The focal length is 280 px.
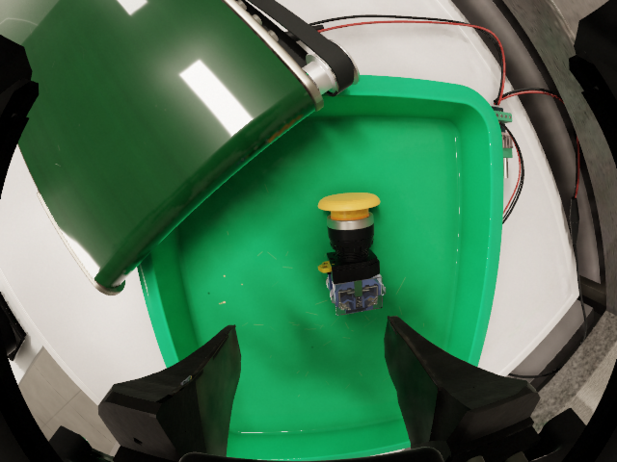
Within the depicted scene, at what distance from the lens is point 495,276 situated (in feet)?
0.557

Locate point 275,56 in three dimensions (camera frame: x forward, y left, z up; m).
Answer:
(0.102, 0.014, 0.075)

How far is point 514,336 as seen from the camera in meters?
0.226

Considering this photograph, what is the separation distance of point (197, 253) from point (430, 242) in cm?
17.1

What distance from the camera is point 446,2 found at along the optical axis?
0.516 feet

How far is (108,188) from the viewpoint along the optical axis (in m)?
0.108

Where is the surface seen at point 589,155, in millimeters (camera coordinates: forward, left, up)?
(129, -218, 59)

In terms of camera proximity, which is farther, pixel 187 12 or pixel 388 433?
pixel 388 433

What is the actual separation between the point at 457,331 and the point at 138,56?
28.7 cm

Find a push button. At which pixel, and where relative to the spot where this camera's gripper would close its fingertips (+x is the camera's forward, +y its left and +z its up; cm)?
[358, 269], offset (4.6, -2.8, 2.4)

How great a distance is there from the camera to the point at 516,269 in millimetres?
209

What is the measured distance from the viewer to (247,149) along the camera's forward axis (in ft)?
0.372

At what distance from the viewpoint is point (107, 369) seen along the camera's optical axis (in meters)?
0.204

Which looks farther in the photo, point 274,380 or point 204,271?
point 274,380

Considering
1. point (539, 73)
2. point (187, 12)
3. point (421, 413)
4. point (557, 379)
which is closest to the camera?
point (421, 413)

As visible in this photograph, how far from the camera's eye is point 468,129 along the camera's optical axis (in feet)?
0.546

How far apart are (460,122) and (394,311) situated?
15.1 cm

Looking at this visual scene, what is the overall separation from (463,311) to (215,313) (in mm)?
195
